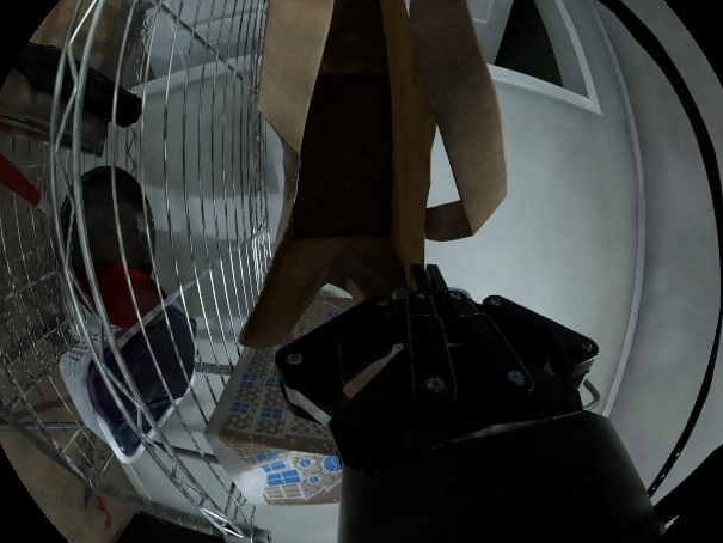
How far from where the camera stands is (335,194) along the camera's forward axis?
474 millimetres

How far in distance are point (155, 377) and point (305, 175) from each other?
1.404ft

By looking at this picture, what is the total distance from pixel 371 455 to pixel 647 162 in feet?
4.87

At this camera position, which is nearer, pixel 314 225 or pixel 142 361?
pixel 142 361

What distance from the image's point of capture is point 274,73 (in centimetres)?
6.4

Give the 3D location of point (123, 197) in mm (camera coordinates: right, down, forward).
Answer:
(-460, -139, 384)

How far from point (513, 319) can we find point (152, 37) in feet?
0.93

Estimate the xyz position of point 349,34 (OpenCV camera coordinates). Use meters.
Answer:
(-0.012, -0.239, 0.208)

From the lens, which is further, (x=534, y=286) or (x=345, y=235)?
(x=534, y=286)

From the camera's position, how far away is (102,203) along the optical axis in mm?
328

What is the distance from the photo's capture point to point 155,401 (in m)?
0.33

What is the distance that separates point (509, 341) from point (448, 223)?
0.07 metres

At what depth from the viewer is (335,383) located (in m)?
0.08

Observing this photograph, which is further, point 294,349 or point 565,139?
point 565,139

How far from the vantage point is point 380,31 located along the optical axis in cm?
23.9

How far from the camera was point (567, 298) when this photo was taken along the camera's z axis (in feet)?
2.48

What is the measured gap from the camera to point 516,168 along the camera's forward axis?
0.68m

